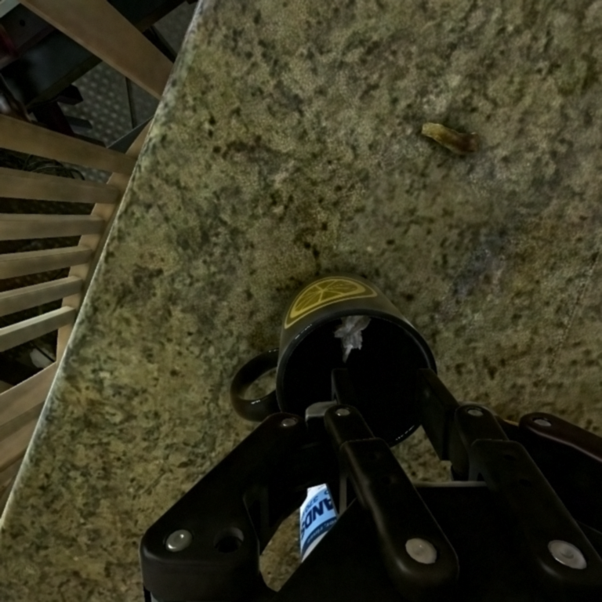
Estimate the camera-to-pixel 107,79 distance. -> about 43.4 in
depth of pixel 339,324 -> about 10.6 in
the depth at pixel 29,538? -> about 13.2 in
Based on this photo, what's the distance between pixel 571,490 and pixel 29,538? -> about 16.8 in
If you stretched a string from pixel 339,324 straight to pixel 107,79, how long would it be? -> about 48.5 in
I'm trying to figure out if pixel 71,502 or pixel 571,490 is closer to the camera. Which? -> pixel 571,490
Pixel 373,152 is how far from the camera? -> about 9.9 in
